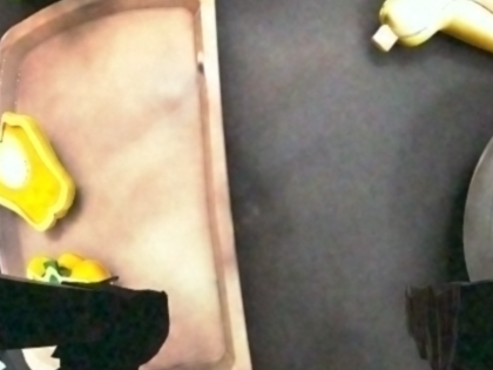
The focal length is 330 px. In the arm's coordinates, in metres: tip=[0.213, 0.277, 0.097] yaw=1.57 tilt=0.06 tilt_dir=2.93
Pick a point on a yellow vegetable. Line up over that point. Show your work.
Yellow vegetable: pixel (39, 200)
Spot straight below the gripper: (283, 260)
Offset right in the image ≈ -0.118 m
Offset up in the image ≈ 0.027 m
Image right, in the arm's axes = (cos(yaw), sin(yaw)) = (cos(1.57), sin(1.57)) = (0.001, 1.000)
Image up, in the arm's axes = (-sin(yaw), cos(yaw)) = (-1.000, 0.001)
Move = offset right * image right + offset up * image up = -0.118 * (0.001, 1.000) + 0.027 * (-1.000, 0.001) = (-0.027, -0.118) m
New position = tip + move = (0.213, 0.277) + (-0.027, -0.118) = (0.186, 0.159) m
Distance to move = sqrt((-0.027)^2 + (-0.118)^2) = 0.121 m
Lined up already (within 0.02 m)? 0.121 >= 0.02, so no
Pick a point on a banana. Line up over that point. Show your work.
Banana: pixel (475, 17)
Spot straight below the gripper: (283, 260)
Offset right in the image ≈ 0.091 m
Offset up in the image ≈ 0.113 m
Image right, in the arm's axes = (cos(yaw), sin(yaw)) = (cos(1.57), sin(1.57)) = (0.001, 1.000)
Image up, in the arm's axes = (-sin(yaw), cos(yaw)) = (-1.000, 0.001)
Move = offset right * image right + offset up * image up = 0.091 * (0.001, 1.000) + 0.113 * (-1.000, 0.001) = (-0.113, 0.091) m
New position = tip + move = (0.213, 0.277) + (-0.113, 0.091) = (0.100, 0.368) m
Distance to move = sqrt((-0.113)^2 + 0.091^2) = 0.145 m
Lined up already (within 0.02 m)? 0.145 >= 0.02, so no
